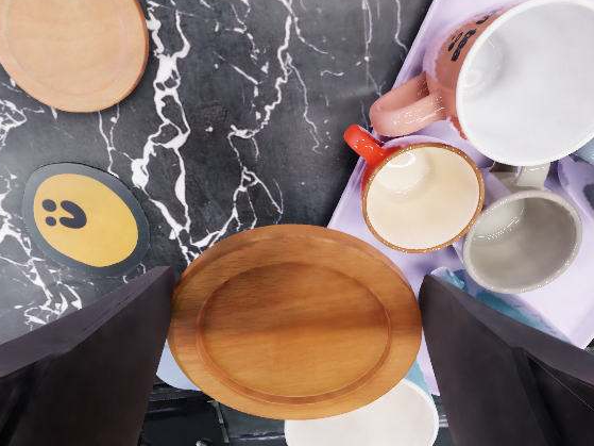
Checking alignment with the pink cup at (567, 77): does the arm go left or right? Reply in plain English. Answer: Easy: right.
How much more must the gripper move forward for its fingers to be level with the pink cup at (567, 77), in millimeters? Reply in plain English. Answer: About 103mm, forward only.
How much reach is still needed along the approach axis to get level with the yellow orange smiley coaster at (72, 196), in millimeters? Reply in plain English. Answer: About 120mm along the axis.
How far would my fingertips travel in a straight line to get to the small red cup at (419, 204), in millimeters? Reply in plain English. Answer: That's about 158mm.
Do you know how far the fingertips are from the plain light brown coaster at (97, 43), in millimeters? Reply in plain English. Answer: My estimate: 191mm.
Gripper needs to go left or right to reach the yellow orange smiley coaster at (72, 196)? Reply in plain English. Answer: Looks like left.
